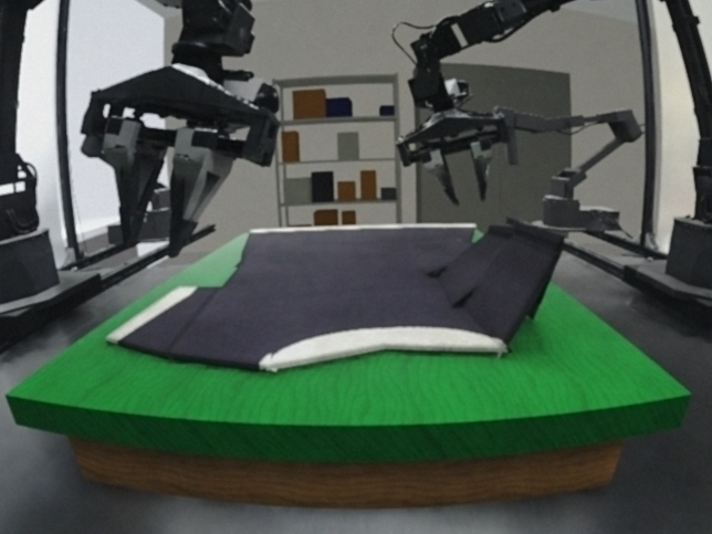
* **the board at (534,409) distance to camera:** 166 mm
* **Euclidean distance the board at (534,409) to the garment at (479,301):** 109 mm
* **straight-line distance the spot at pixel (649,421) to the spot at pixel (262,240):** 493 mm
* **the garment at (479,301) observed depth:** 268 mm
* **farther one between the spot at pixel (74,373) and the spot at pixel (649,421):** the spot at pixel (74,373)
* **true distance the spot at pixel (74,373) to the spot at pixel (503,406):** 228 mm
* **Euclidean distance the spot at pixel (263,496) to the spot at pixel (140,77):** 279 mm
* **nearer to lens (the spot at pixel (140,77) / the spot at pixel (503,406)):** the spot at pixel (503,406)
